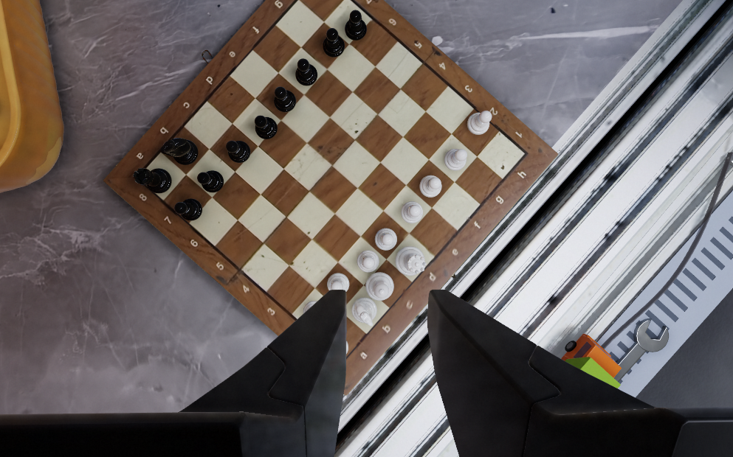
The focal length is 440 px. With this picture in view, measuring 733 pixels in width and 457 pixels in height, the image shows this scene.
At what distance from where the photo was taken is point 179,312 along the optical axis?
0.34 m

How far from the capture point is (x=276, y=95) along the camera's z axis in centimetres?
30.5

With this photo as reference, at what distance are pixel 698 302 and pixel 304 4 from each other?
377 millimetres

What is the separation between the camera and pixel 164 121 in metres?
0.33

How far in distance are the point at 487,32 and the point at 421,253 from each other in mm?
182

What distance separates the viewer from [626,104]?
1.202 feet

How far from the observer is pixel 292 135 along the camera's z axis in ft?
1.08

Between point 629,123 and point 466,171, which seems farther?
point 629,123

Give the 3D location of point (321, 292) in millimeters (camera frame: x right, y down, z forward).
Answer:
(-33, 48, 327)

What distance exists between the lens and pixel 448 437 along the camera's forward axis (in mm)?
343

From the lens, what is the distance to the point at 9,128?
0.27 m

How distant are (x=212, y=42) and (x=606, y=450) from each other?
37.1 centimetres

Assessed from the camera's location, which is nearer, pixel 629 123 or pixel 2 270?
pixel 2 270

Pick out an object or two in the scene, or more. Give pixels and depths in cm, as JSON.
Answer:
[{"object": "wrench", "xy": [641, 341], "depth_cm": 33.8}, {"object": "black pawn", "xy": [305, 74], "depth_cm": 31.7}]

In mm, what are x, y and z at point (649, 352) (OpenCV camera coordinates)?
(217, 96, 342)

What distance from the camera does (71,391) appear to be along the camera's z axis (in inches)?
13.22

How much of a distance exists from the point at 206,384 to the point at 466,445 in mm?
302

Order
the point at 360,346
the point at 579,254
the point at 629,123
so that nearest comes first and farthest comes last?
the point at 360,346 → the point at 579,254 → the point at 629,123
